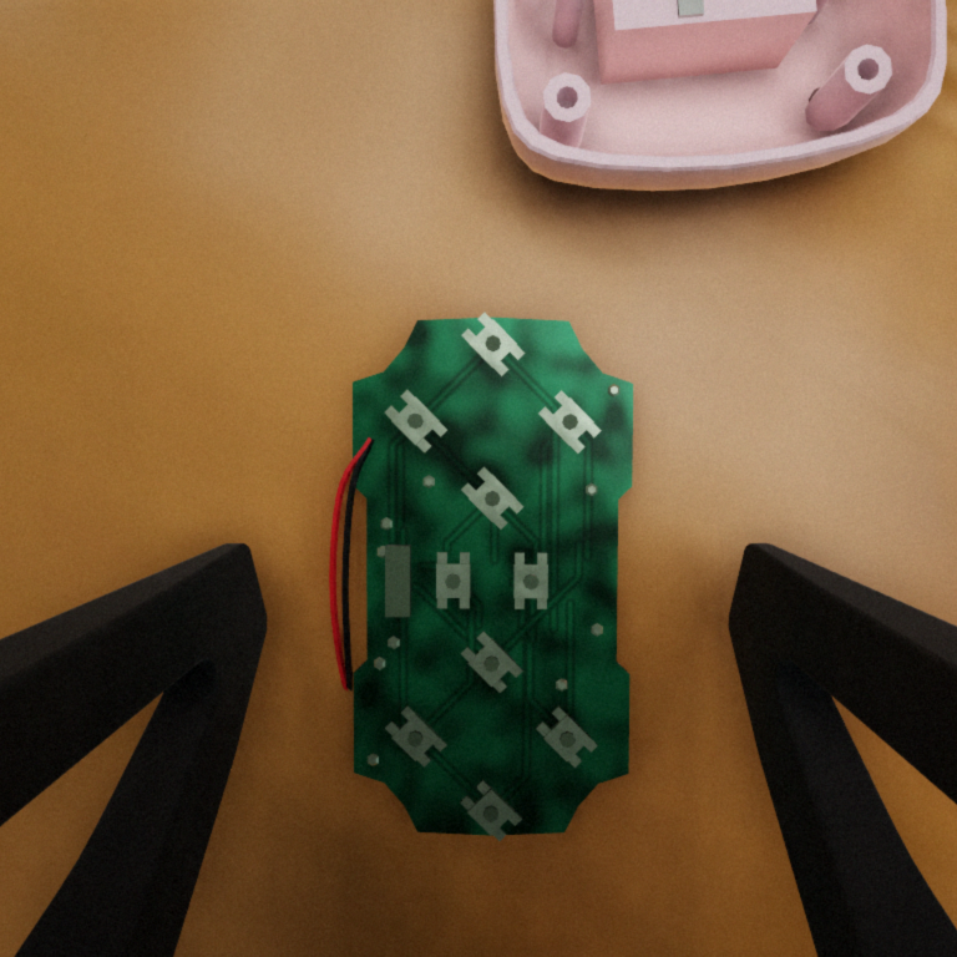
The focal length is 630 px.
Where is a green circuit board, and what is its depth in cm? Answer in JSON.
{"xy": [475, 477], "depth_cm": 8.8}
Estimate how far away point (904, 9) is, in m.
0.078
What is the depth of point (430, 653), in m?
0.089
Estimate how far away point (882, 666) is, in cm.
5.2
